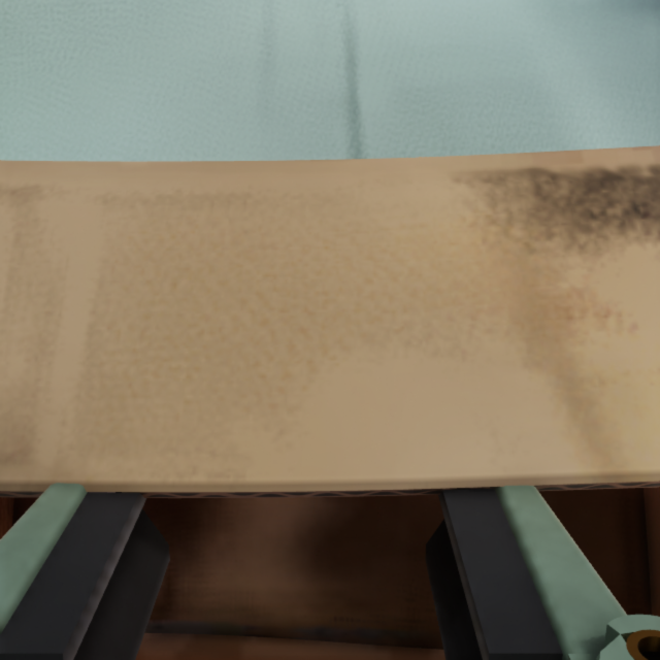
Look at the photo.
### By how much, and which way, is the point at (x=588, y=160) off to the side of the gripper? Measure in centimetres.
Should be 5.0 centimetres right.

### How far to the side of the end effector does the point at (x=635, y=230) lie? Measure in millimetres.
My estimate is 56 millimetres right.

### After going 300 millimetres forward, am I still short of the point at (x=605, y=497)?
no

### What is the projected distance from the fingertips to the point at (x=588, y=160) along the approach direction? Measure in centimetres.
1.9 centimetres along the approach axis.

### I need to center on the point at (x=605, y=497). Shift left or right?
Right, no doubt.

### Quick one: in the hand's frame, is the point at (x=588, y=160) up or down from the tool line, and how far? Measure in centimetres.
For the arm to point straight at the point at (x=588, y=160), its up/down shift in the tool frame is 5.4 centimetres up.

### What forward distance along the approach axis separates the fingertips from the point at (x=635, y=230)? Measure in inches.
0.4 inches or so.

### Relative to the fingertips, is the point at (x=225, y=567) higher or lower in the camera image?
The point at (x=225, y=567) is lower in the camera image.

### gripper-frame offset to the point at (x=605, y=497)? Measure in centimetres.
Shift 9.7 centimetres right, 6.3 centimetres down and 11.5 centimetres forward.

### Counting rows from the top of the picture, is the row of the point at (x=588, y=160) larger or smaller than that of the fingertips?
The row number is smaller for the point at (x=588, y=160).

